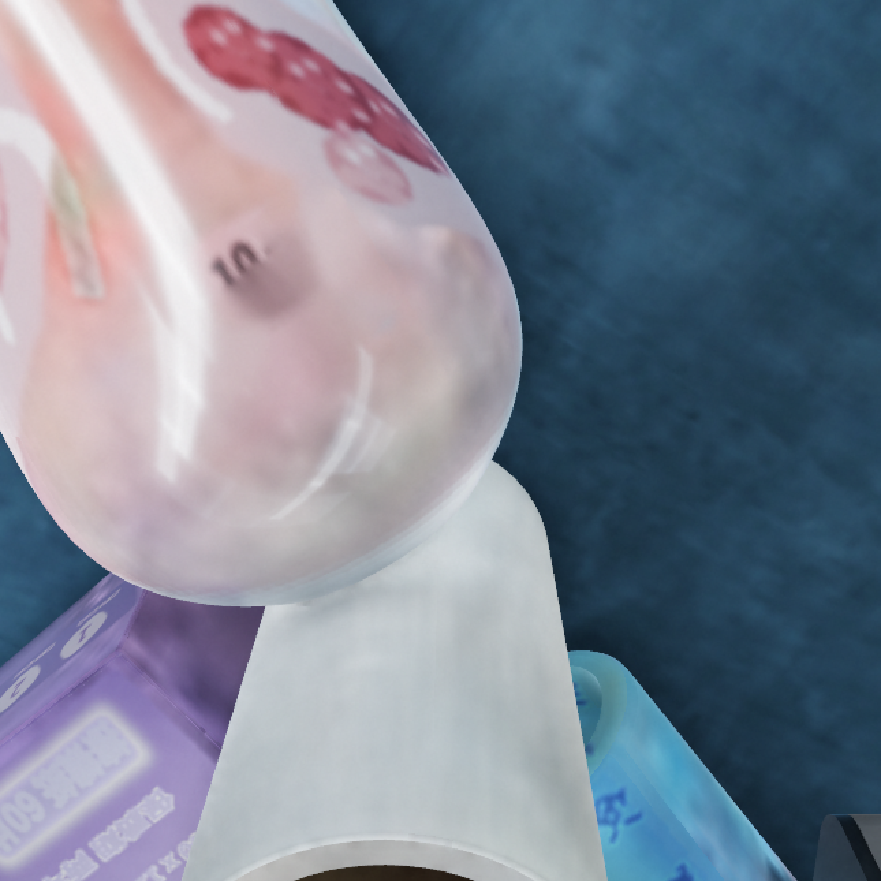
TCP to point x=766, y=223 along tool axis:
8 cm
TCP to point x=272, y=641 along tool axis:
3 cm
TCP to point x=389, y=123 along tool axis:
4 cm
